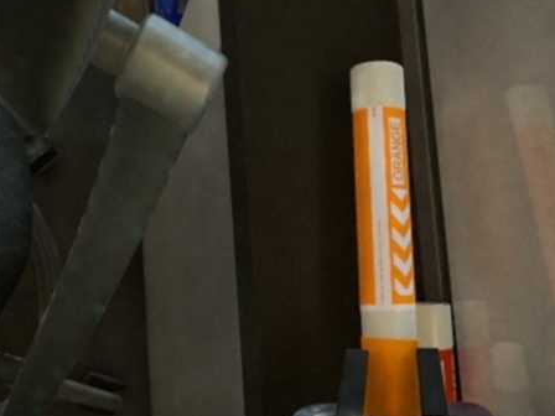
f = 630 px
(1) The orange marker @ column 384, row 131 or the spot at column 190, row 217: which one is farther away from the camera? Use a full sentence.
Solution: From the camera's viewpoint, the farther of the orange marker @ column 384, row 131 and the spot at column 190, row 217 is the spot at column 190, row 217.
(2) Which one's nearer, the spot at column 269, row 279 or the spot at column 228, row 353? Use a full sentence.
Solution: Comparing how far the spot at column 269, row 279 and the spot at column 228, row 353 are from the camera, the nearer is the spot at column 269, row 279.
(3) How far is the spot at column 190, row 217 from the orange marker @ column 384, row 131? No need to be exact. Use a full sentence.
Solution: distance from the spot at column 190, row 217 to the orange marker @ column 384, row 131 is roughly 53 cm
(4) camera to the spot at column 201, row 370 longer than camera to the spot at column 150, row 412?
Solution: No
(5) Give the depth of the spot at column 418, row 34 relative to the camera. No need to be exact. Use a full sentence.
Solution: The spot at column 418, row 34 appears at a camera distance of 26 cm.
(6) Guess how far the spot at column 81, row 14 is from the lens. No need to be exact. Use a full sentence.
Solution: The depth of the spot at column 81, row 14 is 14 cm.
